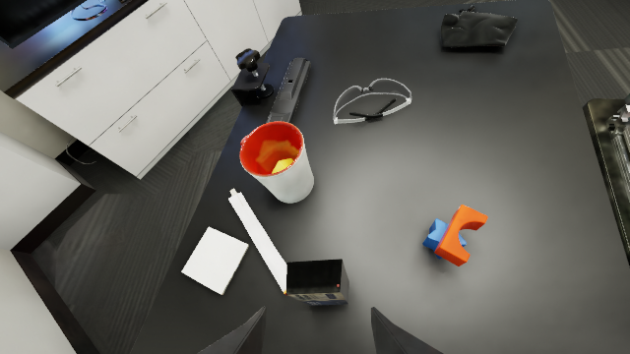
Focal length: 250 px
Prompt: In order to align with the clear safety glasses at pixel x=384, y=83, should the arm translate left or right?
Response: right

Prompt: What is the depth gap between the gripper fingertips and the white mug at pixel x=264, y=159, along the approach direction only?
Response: roughly 20.1 cm

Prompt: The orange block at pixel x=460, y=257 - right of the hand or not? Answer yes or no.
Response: yes

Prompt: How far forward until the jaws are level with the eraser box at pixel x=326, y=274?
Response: roughly 5.5 cm

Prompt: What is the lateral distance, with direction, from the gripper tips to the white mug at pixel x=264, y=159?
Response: left 8.2 cm

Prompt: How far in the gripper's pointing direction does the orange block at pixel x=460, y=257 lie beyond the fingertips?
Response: roughly 9.0 cm

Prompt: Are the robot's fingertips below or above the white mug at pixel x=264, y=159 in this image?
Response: below

